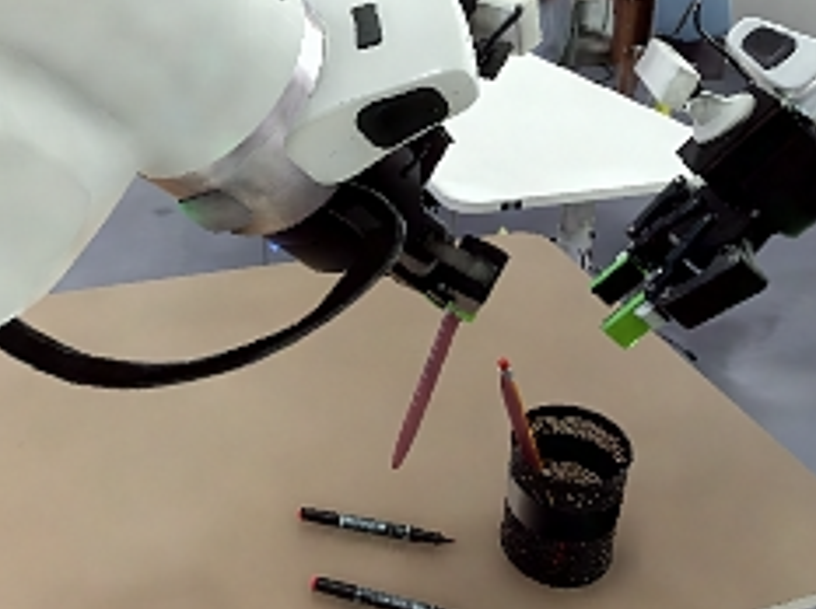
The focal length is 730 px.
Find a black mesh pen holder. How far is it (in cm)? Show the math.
Position in the image: (565, 523)
Edge pixels: (556, 587), (577, 406)
Span in the image = sqrt((577 - 556)^2 + (587 - 406)^2) = 182 px
True span ≈ 12.7 cm
Distance from the camera = focal length * true span / span in the image = 730 * 12.7 / 182 = 50.9 cm
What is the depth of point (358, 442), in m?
0.650
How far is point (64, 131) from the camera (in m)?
0.200
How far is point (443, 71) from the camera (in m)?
0.242
